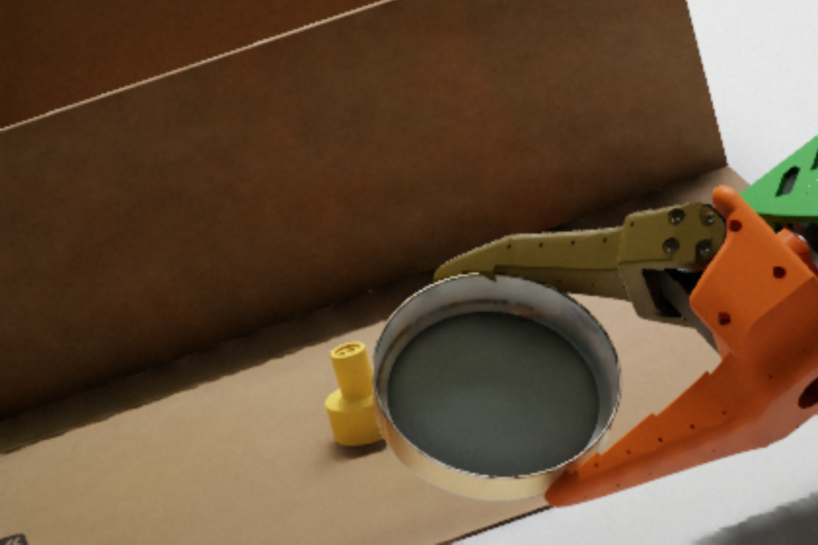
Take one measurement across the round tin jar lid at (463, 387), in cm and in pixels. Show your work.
Physical size ≈ 7.4 cm
Edges: (372, 387), (621, 387)
Size in the image = 621 - 372 = 249 px
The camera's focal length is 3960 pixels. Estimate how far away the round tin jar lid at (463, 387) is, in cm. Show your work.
Depth = focal length · physical size / size in the image = 3960 · 7.4 / 249 = 117.7 cm
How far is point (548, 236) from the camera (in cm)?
119.6
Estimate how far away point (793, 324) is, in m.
1.154
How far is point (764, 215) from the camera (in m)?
1.189
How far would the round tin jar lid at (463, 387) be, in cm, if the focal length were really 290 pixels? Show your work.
Depth = focal length · physical size / size in the image = 290 · 7.4 / 249 = 8.6 cm
